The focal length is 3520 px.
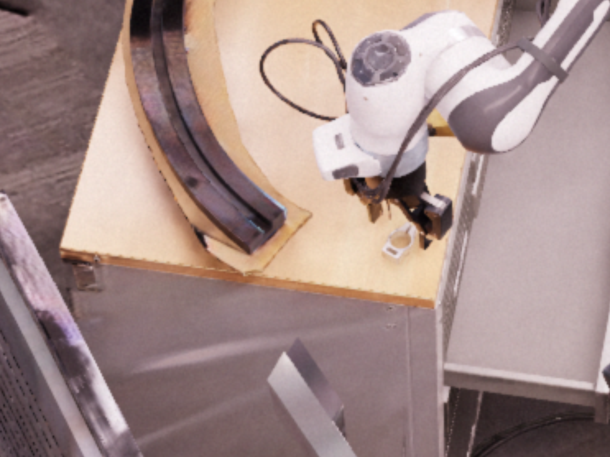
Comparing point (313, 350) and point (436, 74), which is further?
point (313, 350)

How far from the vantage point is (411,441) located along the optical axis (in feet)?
14.537

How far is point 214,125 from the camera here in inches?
166.88

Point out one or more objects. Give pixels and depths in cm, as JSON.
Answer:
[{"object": "black curved track", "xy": [184, 99], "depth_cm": 423.9}]

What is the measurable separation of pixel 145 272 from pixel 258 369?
0.226m

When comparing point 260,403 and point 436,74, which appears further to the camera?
point 260,403

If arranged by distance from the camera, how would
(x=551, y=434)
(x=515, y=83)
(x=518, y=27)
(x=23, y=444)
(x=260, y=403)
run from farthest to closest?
(x=551, y=434), (x=518, y=27), (x=260, y=403), (x=23, y=444), (x=515, y=83)

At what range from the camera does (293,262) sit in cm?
418.9

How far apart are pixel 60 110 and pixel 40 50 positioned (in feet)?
0.408

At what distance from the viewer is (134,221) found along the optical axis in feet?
13.891

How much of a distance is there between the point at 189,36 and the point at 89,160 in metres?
0.196

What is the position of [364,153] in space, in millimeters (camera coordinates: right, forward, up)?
(67, 3973, 84)

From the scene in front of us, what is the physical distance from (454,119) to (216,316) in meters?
0.521

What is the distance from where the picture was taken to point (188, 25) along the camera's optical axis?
432.6 cm

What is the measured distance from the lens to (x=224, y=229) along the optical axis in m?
4.138

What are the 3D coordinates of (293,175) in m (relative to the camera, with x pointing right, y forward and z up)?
(-0.014, 4.261, 0.065)

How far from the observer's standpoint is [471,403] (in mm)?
4782

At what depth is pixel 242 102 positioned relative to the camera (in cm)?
432.6
